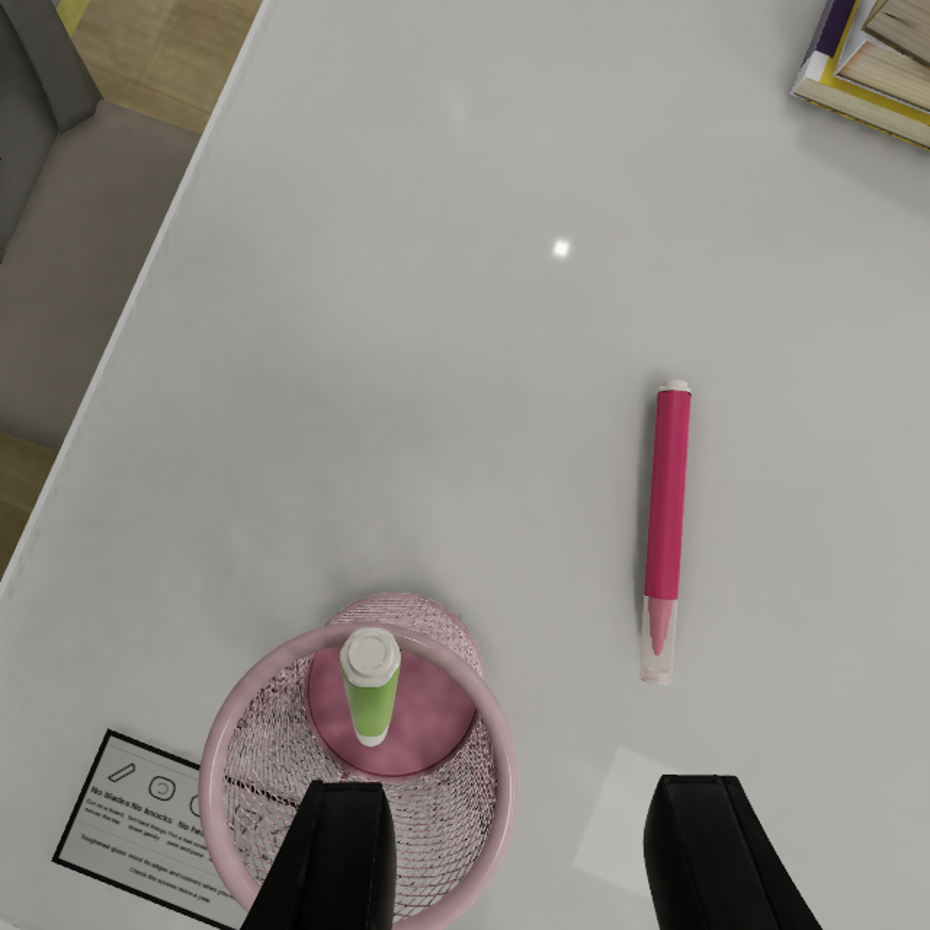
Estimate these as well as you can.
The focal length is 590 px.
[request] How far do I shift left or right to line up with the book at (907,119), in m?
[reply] Roughly 0.194 m to the right for the book at (907,119).
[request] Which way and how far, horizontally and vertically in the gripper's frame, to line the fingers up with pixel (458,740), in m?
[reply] In the end effector's frame, pointing the fingers straight at pixel (458,740) calls for a shift of 0.012 m to the left and 0.119 m down.
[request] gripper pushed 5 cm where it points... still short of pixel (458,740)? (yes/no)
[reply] Yes.
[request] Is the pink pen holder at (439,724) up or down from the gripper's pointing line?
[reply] In the gripper's own frame, pointing straight at the pink pen holder at (439,724) requires the gripper to move down.
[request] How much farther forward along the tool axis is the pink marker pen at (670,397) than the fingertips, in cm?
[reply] I'd say 17.7 cm.
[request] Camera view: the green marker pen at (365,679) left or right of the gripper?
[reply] My answer: left.
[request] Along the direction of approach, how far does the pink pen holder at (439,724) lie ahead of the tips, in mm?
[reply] The pink pen holder at (439,724) is 109 mm ahead.
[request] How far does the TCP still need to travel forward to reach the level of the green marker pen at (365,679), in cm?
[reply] 3.6 cm in the pointing direction.
